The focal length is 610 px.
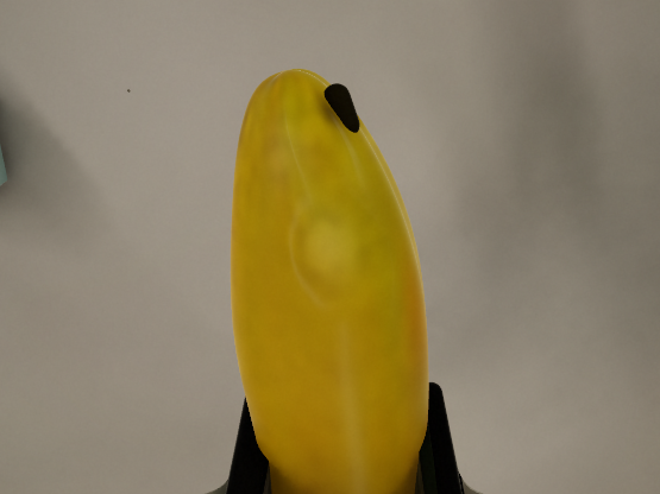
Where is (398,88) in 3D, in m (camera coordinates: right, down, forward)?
(0.030, -0.069, 0.261)

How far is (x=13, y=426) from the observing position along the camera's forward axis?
1.345 feet

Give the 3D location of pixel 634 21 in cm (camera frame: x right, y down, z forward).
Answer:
(12.3, -9.1, 24.0)

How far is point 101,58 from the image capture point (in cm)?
26.0

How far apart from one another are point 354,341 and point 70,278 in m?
0.282

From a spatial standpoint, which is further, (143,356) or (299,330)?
(143,356)

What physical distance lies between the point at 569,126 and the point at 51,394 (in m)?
0.341

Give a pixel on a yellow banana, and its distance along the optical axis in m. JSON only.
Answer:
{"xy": [350, 268], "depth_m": 0.083}

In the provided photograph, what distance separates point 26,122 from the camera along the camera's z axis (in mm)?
279

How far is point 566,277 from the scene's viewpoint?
31.7 centimetres

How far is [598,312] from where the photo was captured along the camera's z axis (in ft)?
1.085

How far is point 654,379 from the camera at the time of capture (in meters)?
0.360

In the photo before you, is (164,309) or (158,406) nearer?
(164,309)

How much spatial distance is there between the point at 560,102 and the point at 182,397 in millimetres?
279

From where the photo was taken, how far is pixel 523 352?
351 mm

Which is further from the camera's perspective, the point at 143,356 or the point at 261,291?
the point at 143,356

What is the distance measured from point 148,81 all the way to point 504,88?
15.4cm

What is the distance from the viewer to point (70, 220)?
0.310m
